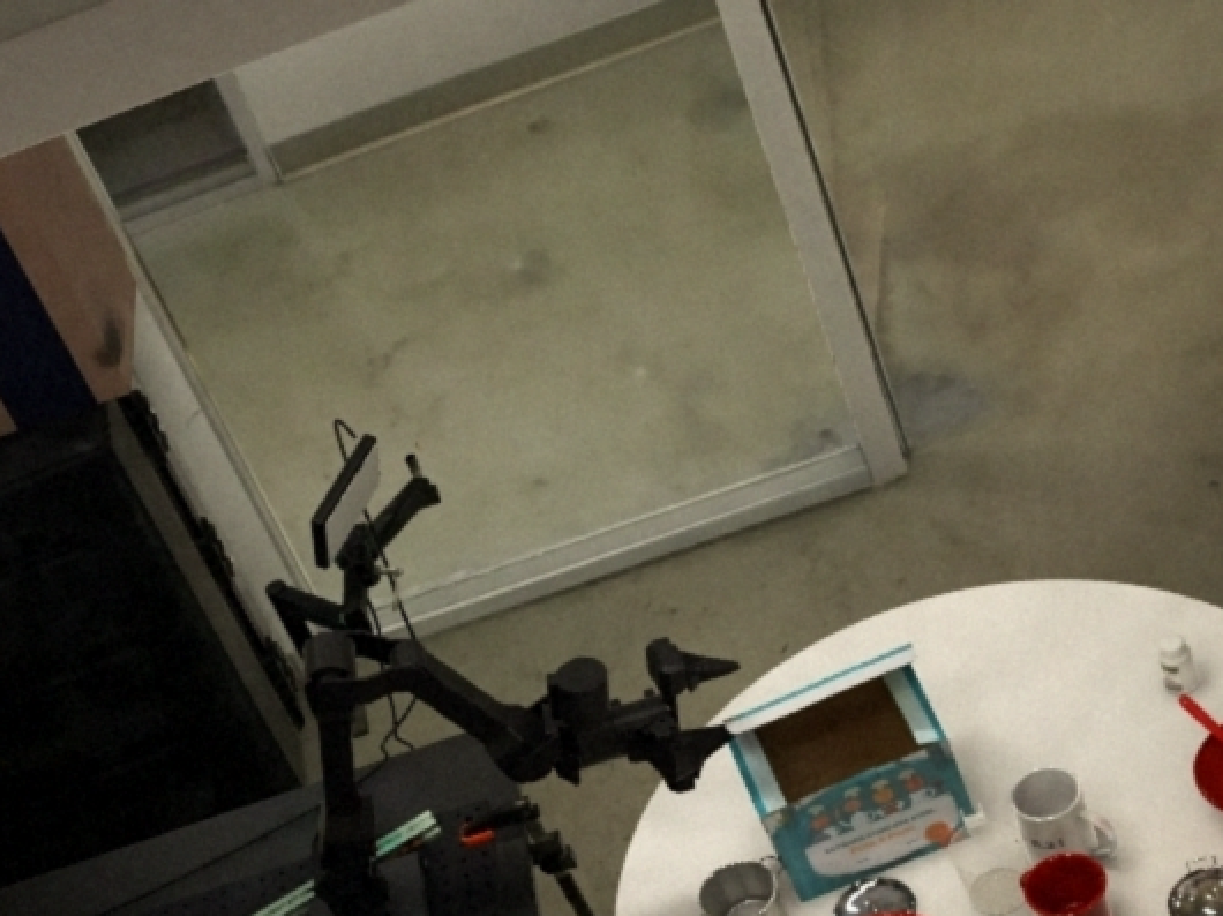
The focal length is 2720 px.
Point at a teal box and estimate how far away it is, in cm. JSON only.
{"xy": [822, 806], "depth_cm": 311.3}
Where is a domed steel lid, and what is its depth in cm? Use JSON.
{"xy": [1217, 891], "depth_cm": 294.7}
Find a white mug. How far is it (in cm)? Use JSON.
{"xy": [1053, 827], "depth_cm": 305.0}
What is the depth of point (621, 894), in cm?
330.7
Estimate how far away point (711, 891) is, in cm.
319.7
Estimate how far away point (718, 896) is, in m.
3.210
